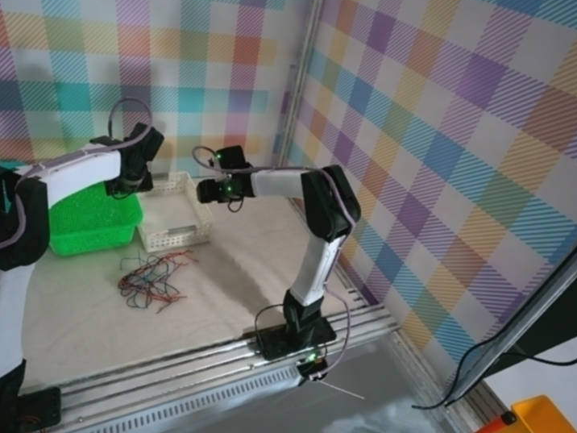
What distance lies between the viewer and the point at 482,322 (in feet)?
2.761

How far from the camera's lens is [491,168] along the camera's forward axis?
2.567ft

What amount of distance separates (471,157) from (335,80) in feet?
1.838

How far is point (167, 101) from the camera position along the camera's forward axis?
124.0 cm

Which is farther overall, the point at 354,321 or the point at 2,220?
the point at 354,321

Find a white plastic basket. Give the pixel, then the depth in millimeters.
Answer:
(166, 223), 1197 millimeters

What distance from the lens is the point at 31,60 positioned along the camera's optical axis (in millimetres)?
1014

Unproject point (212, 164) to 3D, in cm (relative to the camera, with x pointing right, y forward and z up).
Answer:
(-20.7, 102.3, 14.0)

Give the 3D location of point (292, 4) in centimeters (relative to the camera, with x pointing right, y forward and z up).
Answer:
(1.1, 121.5, 68.3)

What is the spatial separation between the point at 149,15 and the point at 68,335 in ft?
2.857

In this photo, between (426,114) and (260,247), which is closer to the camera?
(426,114)

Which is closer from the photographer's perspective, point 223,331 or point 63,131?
point 223,331

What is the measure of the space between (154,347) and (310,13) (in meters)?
1.099

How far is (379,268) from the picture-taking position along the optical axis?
112.9 cm

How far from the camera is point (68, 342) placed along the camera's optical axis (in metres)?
0.832

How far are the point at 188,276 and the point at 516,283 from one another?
2.587 ft

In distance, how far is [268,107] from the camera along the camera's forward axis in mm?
1417

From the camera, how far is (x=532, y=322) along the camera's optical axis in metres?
0.728
